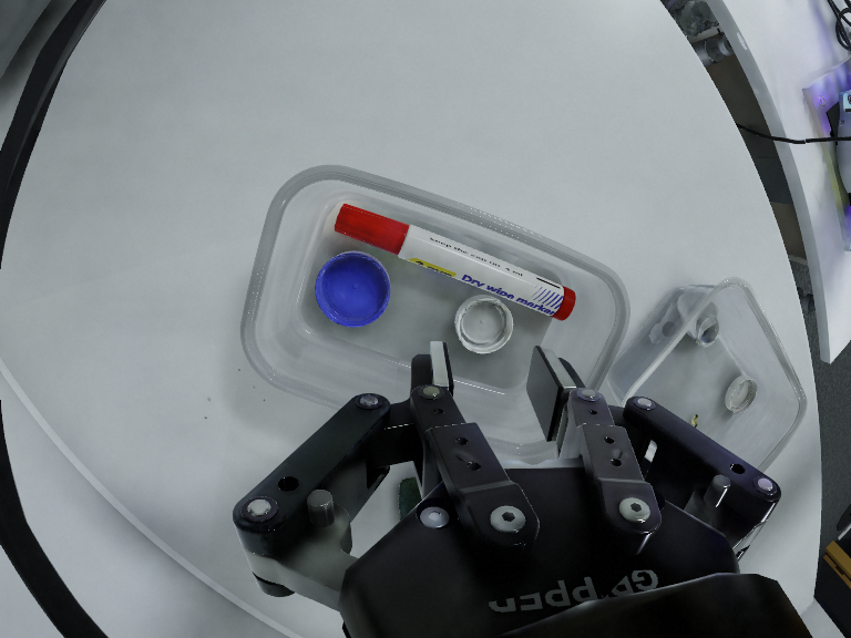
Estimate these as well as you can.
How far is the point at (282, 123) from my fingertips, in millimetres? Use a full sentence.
Right now, the point at (282, 123) is 167 mm from the gripper tips.
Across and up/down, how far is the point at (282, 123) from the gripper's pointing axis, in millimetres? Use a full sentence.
The in-plane displacement from the gripper axis to the point at (282, 123) amounts to 103 mm left and 106 mm up.
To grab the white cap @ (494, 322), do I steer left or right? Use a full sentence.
Relative to the end effector, the white cap @ (494, 322) falls on the right.
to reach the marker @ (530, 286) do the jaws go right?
Yes.
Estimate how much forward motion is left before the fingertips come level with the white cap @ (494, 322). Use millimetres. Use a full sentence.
Projected onto the approach axis, the distance from the fingertips to the white cap @ (494, 322) comes to 69 mm.
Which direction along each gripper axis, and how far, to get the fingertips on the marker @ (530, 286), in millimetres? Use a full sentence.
Measured from the fingertips in the end effector's frame, the marker @ (530, 286) lies 30 mm right, 17 mm up and 56 mm forward.
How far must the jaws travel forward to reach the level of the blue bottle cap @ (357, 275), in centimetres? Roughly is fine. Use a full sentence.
The axial distance from the jaws to the blue bottle cap @ (357, 275) is 7 cm.
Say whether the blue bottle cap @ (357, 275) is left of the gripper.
Yes.
